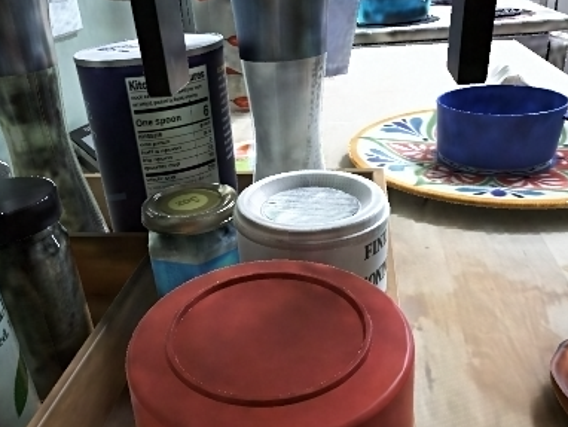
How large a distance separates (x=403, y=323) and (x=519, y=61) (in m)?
0.917

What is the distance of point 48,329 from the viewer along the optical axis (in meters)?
0.231

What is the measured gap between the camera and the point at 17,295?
0.719 ft

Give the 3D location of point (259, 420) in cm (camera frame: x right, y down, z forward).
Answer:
(-0.4, 3.2, 8.2)

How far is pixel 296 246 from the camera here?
151mm

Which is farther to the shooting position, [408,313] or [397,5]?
[397,5]

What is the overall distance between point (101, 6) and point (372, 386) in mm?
535

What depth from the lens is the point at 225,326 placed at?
0.104 metres

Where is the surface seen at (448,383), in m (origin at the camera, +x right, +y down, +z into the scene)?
(0.079, 0.082, 0.260)

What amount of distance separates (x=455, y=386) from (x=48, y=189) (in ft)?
0.681

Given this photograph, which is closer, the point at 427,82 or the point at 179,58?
the point at 179,58

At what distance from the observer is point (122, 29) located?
1.877 ft

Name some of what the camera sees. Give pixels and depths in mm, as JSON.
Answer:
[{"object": "blue kettle", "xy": [400, 5], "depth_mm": 1315}, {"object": "blue container", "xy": [522, 130], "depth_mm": 449}]

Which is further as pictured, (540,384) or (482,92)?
(482,92)

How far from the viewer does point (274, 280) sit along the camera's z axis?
0.119 m

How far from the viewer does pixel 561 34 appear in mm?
1392

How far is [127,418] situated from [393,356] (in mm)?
181

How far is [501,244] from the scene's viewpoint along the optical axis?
0.375 m
